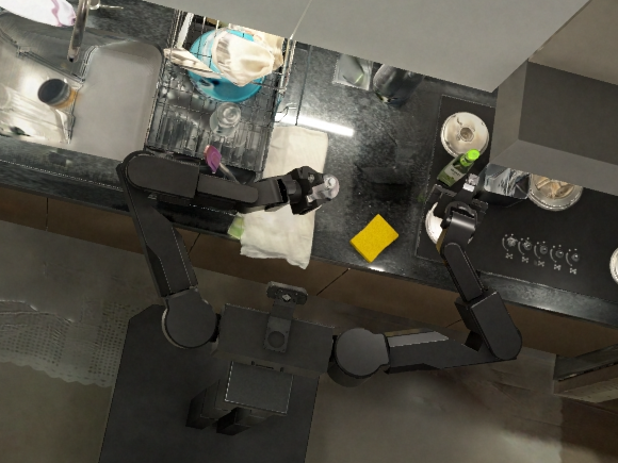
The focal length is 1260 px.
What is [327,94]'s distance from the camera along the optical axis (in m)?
3.358

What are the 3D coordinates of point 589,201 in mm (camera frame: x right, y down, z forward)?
(757, -81, 3440)

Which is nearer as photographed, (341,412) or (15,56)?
(15,56)

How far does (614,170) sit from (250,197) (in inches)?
33.46

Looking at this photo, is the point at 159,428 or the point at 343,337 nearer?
the point at 343,337

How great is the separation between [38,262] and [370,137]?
50.06 inches

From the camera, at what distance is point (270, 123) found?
323.9 centimetres

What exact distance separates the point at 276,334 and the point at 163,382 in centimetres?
97.0

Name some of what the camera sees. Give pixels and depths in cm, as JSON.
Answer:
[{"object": "white rag", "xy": [43, 0], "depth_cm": 324.4}]

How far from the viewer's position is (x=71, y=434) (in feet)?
12.853

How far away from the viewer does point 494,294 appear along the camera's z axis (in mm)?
3003

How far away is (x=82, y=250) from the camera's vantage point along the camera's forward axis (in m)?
4.053

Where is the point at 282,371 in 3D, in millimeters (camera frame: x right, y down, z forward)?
(-61, 327, 2932)

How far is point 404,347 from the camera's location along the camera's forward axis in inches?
117.12

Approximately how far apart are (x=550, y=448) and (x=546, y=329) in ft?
1.930

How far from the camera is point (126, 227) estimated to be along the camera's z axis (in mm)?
3640

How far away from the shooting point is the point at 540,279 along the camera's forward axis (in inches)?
132.29

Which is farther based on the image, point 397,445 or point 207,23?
point 397,445
